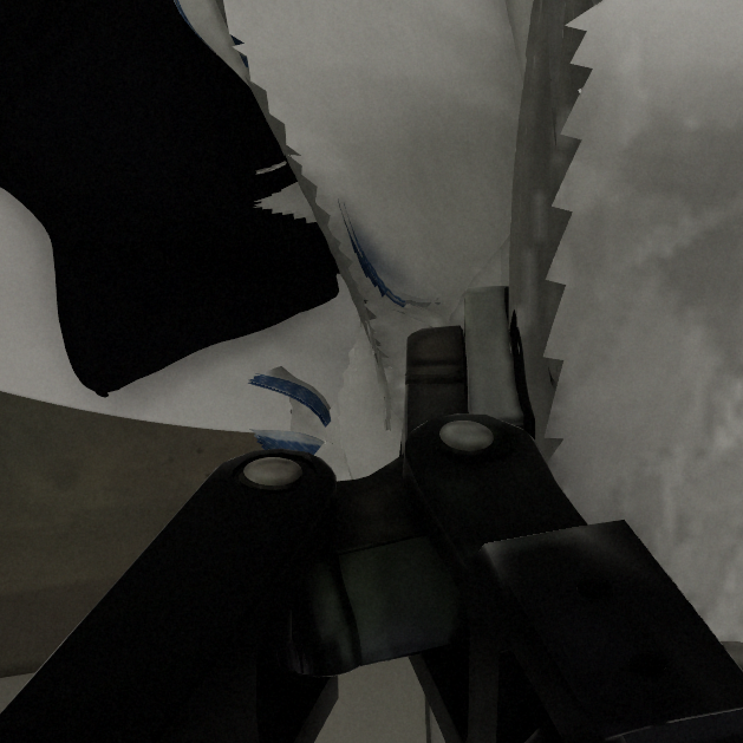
end effector tip to the spot at 242,234 distance: 247 mm
the spot at 95,410 lateral offset from jaws: left: 158 mm
measured fingertip distance to the spot at 188,271: 324 mm
